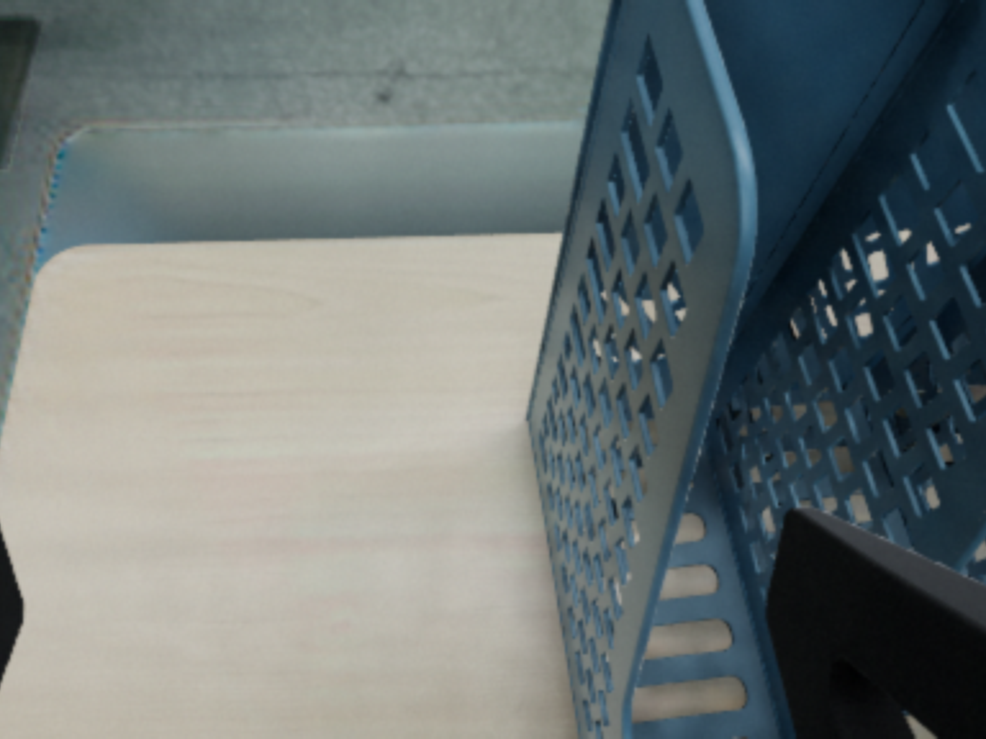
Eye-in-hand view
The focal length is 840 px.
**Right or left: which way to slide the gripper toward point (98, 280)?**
Left

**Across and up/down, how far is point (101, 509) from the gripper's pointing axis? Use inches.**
6 in left; 7 in down

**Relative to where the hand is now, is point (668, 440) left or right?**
Right

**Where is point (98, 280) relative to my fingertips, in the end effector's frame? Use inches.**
7 in left; 4 in down; 14 in forward

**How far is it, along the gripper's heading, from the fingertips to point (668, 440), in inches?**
4 in

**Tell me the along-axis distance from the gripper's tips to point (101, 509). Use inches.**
10 in

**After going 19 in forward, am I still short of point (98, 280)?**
No

